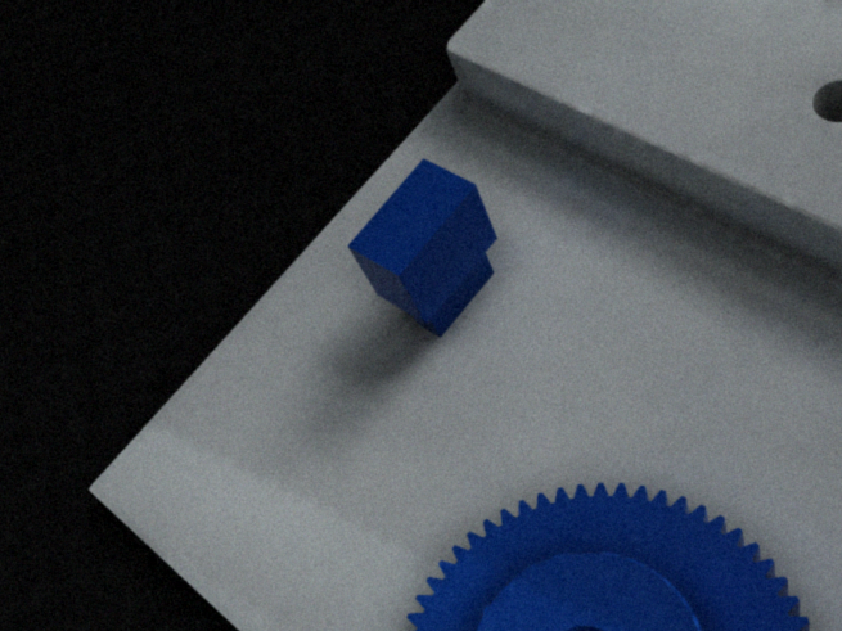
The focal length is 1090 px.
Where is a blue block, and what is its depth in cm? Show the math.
Pixel: (447, 270)
Edge pixels: (387, 300), (478, 191)
Apparent size = √((478 − 387)² + (300 − 191)²) = 142 px
Physical size ≈ 2.6 cm
Distance from the camera = focal length × physical size / apparent size = 1090 × 2.6 / 142 = 20.0 cm
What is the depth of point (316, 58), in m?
0.26
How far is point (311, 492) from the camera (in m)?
0.20
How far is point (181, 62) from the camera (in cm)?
26.9
